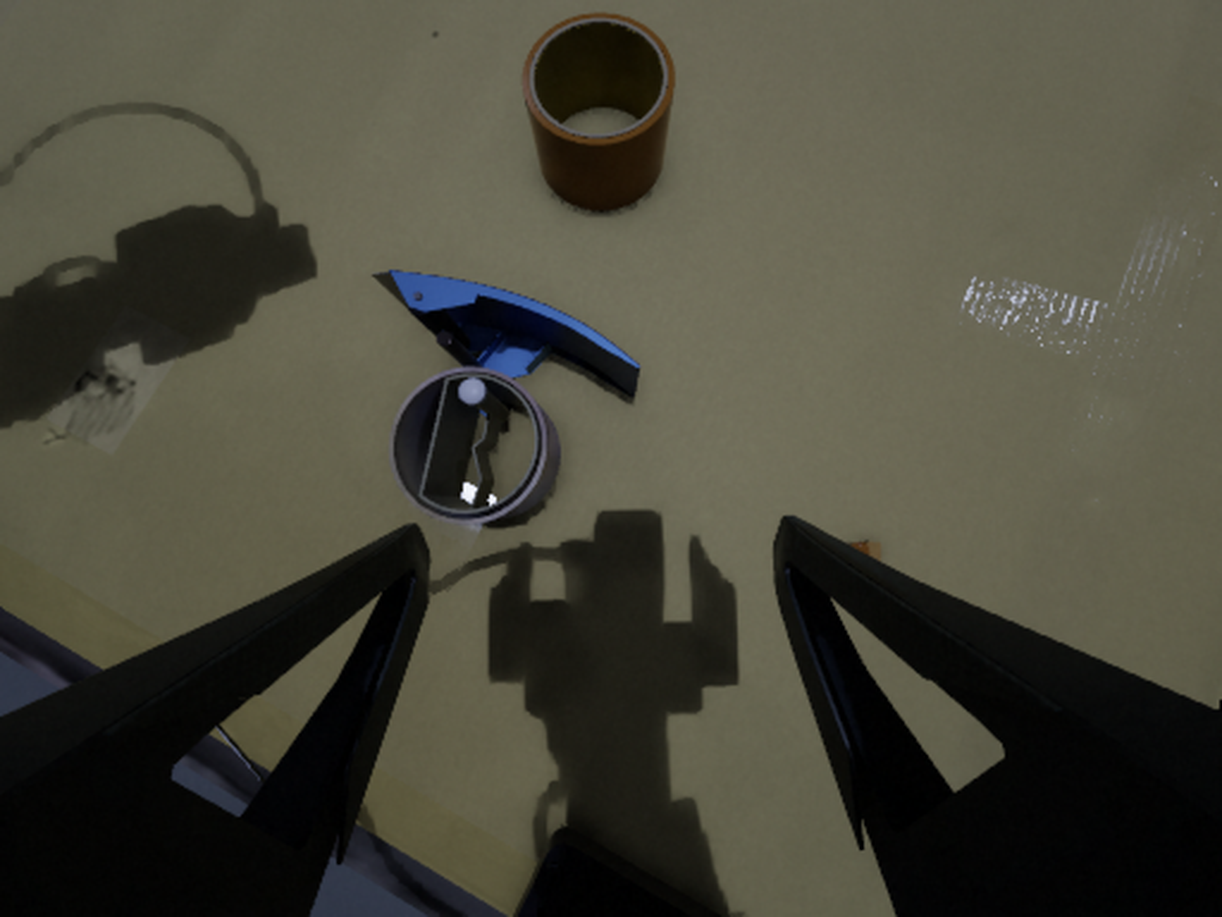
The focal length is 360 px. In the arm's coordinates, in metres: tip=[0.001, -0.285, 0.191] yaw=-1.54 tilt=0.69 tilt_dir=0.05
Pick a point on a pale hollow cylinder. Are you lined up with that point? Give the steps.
Pale hollow cylinder: at (411, 452)
Spot straight below the gripper: (608, 519)
Gap right in the image ~ -0.109 m
Gap up in the image ~ 0.041 m
Image right, in the arm's axes = (cos(yaw), sin(yaw)) = (cos(-1.54), sin(-1.54)) = (0.031, -1.000)
Image up, in the arm's axes = (-sin(yaw), cos(yaw)) = (1.000, 0.031)
Move = gap right * image right + gap up * image up = -0.109 * (0.031, -1.000) + 0.041 * (1.000, 0.031) = (0.038, 0.110) m
Goal = tip + move = (0.001, -0.285) + (0.038, 0.110) = (0.039, -0.175) m
Length of the move = sqrt(0.038**2 + 0.110**2) = 0.116 m
Lined up (within 0.02 m)? 0.116 >= 0.02, so no
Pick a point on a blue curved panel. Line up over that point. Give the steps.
Blue curved panel: at (476, 318)
Spot straight below the gripper: (608, 519)
Gap right in the image ~ -0.082 m
Gap up in the image ~ 0.131 m
Image right, in the arm's axes = (cos(yaw), sin(yaw)) = (cos(-1.54), sin(-1.54)) = (0.031, -1.000)
Image up, in the arm's axes = (-sin(yaw), cos(yaw)) = (1.000, 0.031)
Move = gap right * image right + gap up * image up = -0.082 * (0.031, -1.000) + 0.131 * (1.000, 0.031) = (0.128, 0.086) m
Goal = tip + move = (0.001, -0.285) + (0.128, 0.086) = (0.129, -0.199) m
Length of the move = sqrt(0.128**2 + 0.086**2) = 0.154 m
Lined up already (within 0.02 m)? 0.154 >= 0.02, so no
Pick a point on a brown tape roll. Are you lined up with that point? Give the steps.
Brown tape roll: at (616, 75)
Spot straight below the gripper: (608, 519)
Gap right in the image ~ 0.013 m
Gap up in the image ~ 0.297 m
Image right, in the arm's axes = (cos(yaw), sin(yaw)) = (cos(-1.54), sin(-1.54)) = (0.031, -1.000)
Image up, in the arm's axes = (-sin(yaw), cos(yaw)) = (1.000, 0.031)
Move = gap right * image right + gap up * image up = 0.013 * (0.031, -1.000) + 0.297 * (1.000, 0.031) = (0.297, -0.004) m
Goal = tip + move = (0.001, -0.285) + (0.297, -0.004) = (0.298, -0.289) m
Length of the move = sqrt(0.297**2 + (-0.004)**2) = 0.297 m
Lined up (within 0.02 m)? 0.297 >= 0.02, so no
